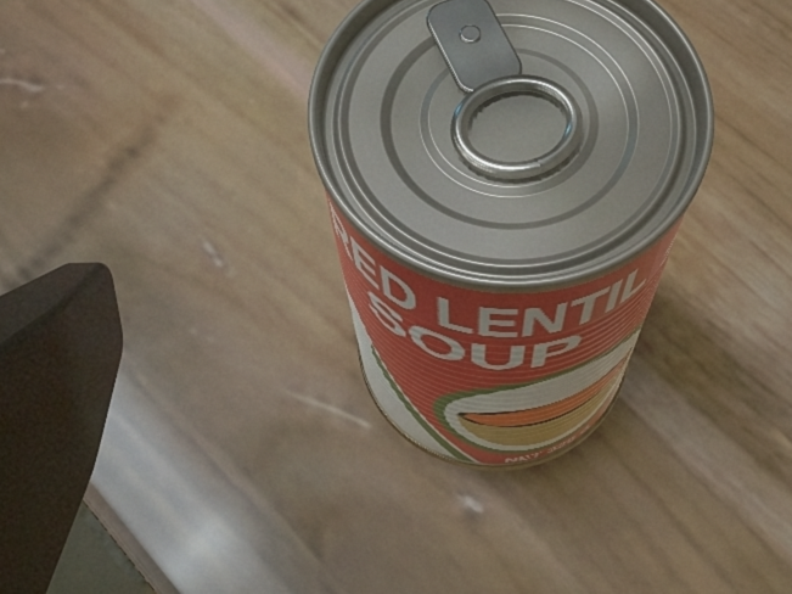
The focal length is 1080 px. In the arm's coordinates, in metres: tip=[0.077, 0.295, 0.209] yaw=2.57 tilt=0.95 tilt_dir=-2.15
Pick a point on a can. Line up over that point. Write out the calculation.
Can: pixel (550, 77)
Going straight down, the gripper lands at: (492, 569)
Error right in the picture ≈ 0.010 m
Error up in the picture ≈ 0.064 m
Picture right, in the arm's axes = (cos(yaw), sin(yaw)) = (cos(2.57), sin(2.57)) = (-0.841, 0.541)
Picture up, in the arm's axes = (-sin(yaw), cos(yaw)) = (-0.541, -0.841)
Move = error right · picture right + error up · picture up = 0.010 · (-0.841, 0.541) + 0.064 · (-0.541, -0.841) = (-0.043, -0.048) m
Target = tip + move = (0.077, 0.295) + (-0.043, -0.048) = (0.034, 0.247) m
Length of the move = √((-0.043)² + (-0.048)²) = 0.064 m
Lined up already (within 0.02 m)? 0.064 ≥ 0.02, so no
